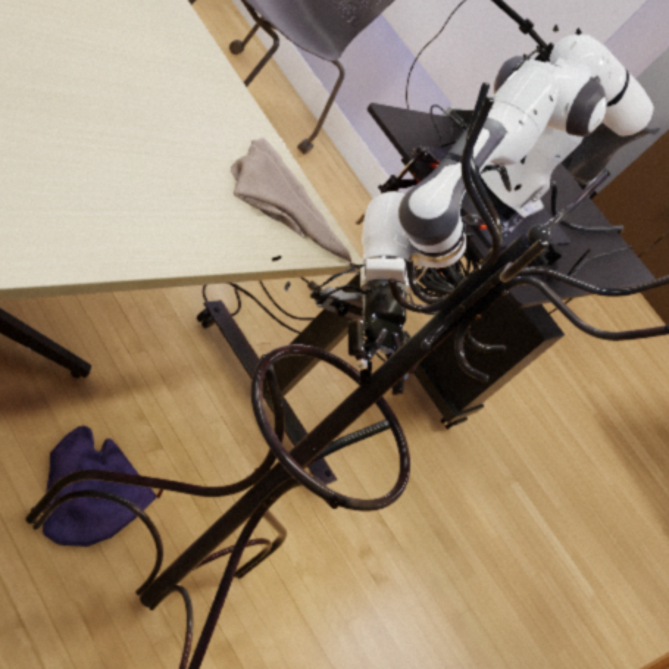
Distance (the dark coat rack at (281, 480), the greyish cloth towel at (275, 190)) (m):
0.58
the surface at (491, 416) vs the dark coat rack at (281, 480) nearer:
dark coat rack at (281, 480)
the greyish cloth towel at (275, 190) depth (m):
1.86
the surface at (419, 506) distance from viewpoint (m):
2.77
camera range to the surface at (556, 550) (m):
3.09
